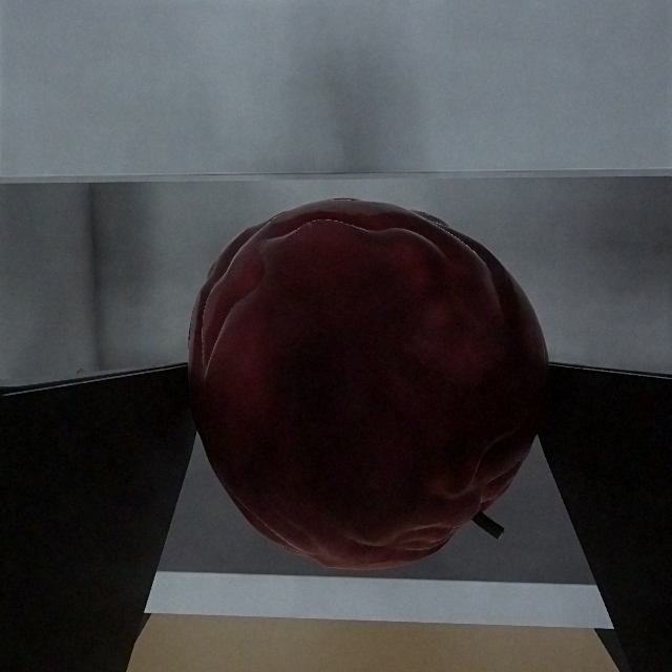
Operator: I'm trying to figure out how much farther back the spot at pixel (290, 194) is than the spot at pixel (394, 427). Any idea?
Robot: 23.4 cm.
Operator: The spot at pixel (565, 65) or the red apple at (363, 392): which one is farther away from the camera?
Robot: The spot at pixel (565, 65).
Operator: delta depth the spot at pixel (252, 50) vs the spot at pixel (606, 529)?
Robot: 6.0 cm.
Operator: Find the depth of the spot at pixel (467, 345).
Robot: 8.9 cm.
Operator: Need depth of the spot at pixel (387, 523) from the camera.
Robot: 9.6 cm.
